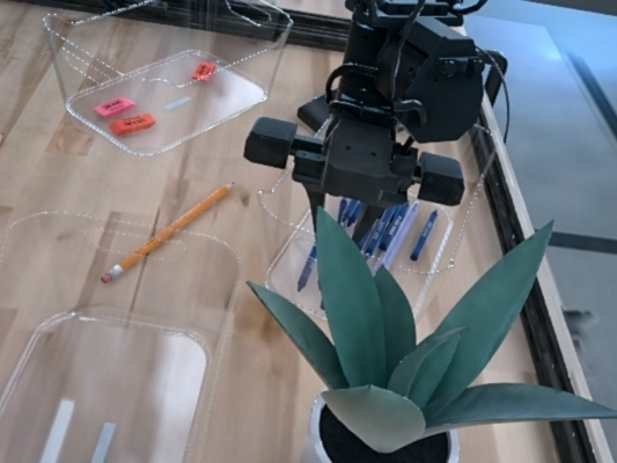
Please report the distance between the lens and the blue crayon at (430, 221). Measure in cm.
72.2
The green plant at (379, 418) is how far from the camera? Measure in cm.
31.7
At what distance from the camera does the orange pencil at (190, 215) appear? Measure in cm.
67.9
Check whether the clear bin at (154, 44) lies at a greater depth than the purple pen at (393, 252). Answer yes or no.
yes
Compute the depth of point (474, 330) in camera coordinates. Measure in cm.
42.3
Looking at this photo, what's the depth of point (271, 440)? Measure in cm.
51.7
